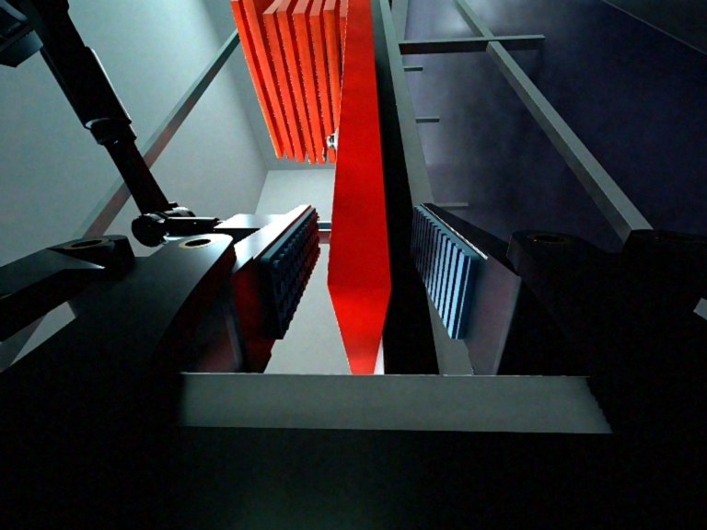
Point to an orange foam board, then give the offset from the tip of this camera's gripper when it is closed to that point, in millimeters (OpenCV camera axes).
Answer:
(349, 276), offset (-7, 18, -27)

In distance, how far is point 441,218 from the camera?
0.268 ft

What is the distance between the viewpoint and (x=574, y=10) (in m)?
0.91

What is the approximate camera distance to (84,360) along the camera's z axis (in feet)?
0.06

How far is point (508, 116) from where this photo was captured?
1.33 metres

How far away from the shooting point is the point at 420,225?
9.6 cm

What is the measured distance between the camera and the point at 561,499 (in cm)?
1.4

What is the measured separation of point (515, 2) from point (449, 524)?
1.96m

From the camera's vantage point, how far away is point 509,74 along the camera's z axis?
0.92 m

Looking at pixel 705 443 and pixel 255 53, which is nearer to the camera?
pixel 705 443

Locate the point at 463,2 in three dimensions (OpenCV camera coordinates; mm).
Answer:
(594, -1418, 1384)

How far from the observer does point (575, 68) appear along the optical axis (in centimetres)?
90.9

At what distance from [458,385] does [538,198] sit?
1.37 meters

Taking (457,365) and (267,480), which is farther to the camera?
(457,365)

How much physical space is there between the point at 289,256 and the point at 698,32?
107.8 cm

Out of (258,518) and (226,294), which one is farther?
(226,294)

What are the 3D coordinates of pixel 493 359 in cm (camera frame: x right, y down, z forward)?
(2.6, 1.8, 4.8)

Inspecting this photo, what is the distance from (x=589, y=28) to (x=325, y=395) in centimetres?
139.6
